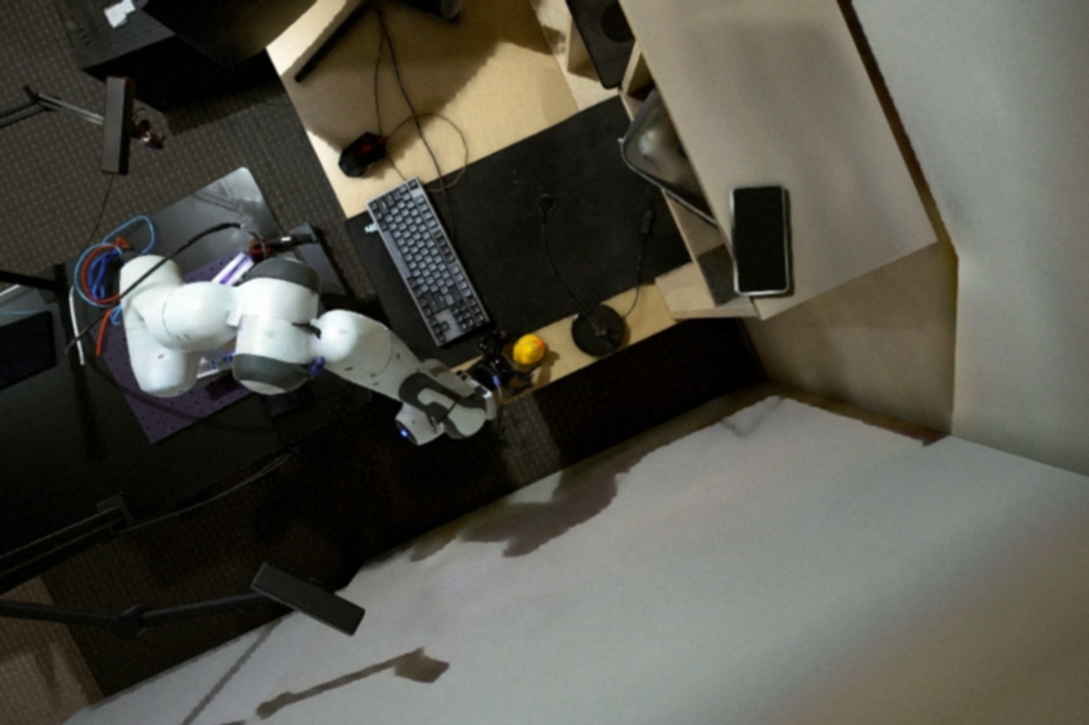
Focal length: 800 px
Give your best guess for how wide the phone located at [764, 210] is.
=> 7cm.
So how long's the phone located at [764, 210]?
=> 14cm.
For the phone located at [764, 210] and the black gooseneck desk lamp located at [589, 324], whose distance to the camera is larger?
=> The black gooseneck desk lamp.
